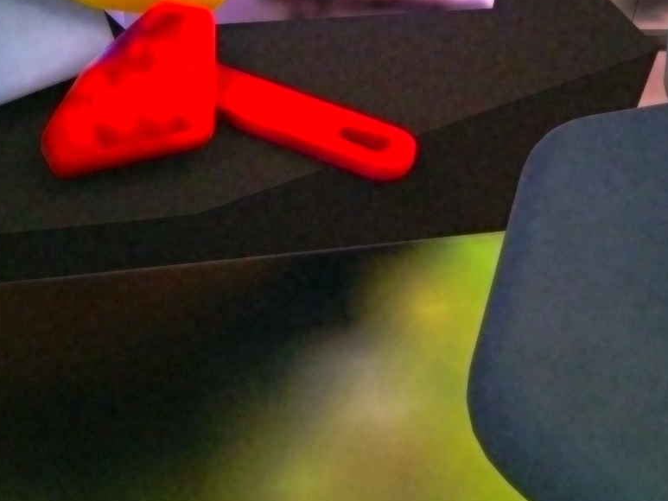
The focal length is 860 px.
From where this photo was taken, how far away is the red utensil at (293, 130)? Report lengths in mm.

about 314 mm

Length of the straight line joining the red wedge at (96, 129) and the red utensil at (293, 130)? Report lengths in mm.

about 70 mm

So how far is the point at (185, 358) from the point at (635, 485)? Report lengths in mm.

about 115 mm

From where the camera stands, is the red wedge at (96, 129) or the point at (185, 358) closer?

the point at (185, 358)

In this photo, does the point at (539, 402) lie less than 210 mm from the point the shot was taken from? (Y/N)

Y

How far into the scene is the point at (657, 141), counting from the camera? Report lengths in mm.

about 199 mm

